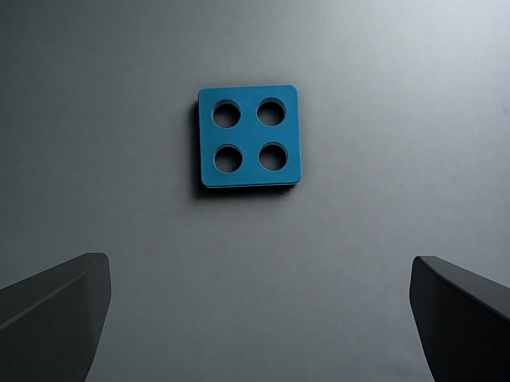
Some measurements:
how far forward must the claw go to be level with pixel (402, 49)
~155 millimetres
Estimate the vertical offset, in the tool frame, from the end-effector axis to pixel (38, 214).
down: 35 millimetres
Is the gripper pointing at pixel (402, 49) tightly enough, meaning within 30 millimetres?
no
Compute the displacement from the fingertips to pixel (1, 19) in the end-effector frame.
left: 120 millimetres, then up: 49 millimetres, then forward: 161 millimetres
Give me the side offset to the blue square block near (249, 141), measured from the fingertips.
left: 4 millimetres
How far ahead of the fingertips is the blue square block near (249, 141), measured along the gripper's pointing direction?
~130 millimetres
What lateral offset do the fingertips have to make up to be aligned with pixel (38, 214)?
left: 100 millimetres
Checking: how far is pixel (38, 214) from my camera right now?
~241 millimetres
